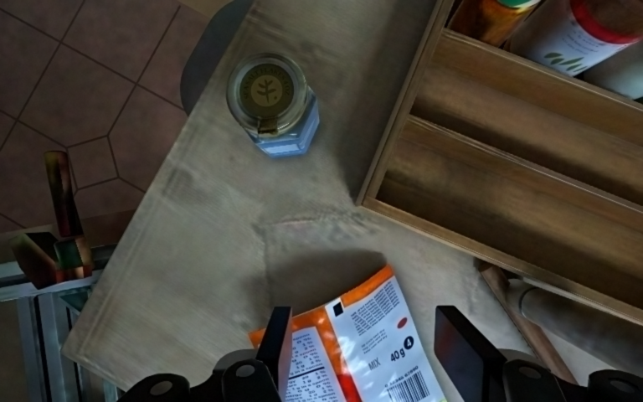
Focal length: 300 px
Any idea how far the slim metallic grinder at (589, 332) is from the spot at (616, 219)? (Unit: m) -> 0.119
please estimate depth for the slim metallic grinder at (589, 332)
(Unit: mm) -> 159
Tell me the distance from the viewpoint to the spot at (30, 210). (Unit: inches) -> 47.5
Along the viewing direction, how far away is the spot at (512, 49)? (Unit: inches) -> 8.9
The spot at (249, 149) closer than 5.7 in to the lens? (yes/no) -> No
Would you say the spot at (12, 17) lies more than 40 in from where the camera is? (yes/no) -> Yes
